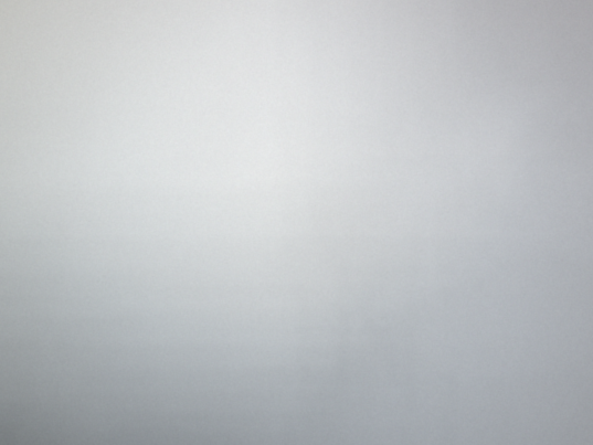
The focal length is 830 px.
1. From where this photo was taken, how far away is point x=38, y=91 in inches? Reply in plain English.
The z-distance from the camera to point x=38, y=91 is 1.9 in.
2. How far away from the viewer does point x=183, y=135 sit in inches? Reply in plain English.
From the look of it, point x=183, y=135 is 1.9 in from the camera.
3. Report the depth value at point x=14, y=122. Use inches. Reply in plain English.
Point x=14, y=122 lies at roughly 1.9 in from the camera.
